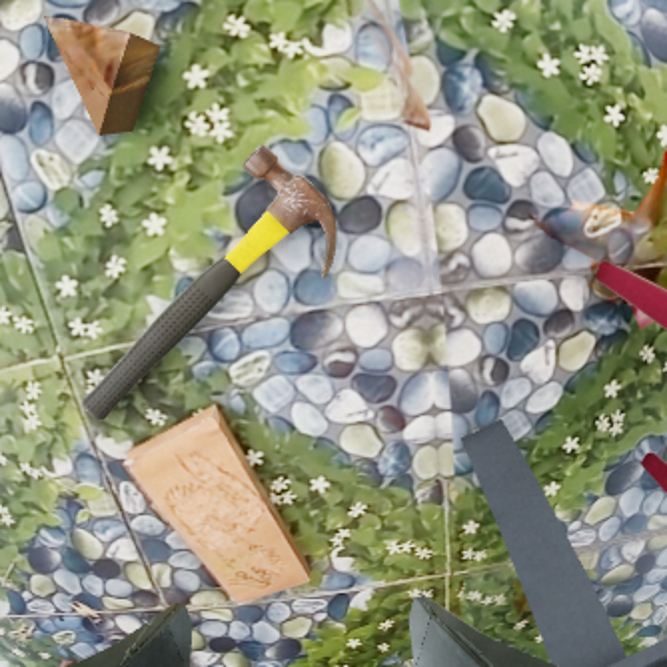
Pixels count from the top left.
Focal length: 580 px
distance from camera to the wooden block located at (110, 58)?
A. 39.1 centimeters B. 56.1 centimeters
A

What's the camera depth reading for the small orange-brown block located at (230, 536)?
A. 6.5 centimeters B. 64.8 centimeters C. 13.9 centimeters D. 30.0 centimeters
B

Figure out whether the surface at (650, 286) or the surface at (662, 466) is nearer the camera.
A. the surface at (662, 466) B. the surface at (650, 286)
B

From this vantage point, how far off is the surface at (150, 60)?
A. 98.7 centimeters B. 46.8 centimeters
B

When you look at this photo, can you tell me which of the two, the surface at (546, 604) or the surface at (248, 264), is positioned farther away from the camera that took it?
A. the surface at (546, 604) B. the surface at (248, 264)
B

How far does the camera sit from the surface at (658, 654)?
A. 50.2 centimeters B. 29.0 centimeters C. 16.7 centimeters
B

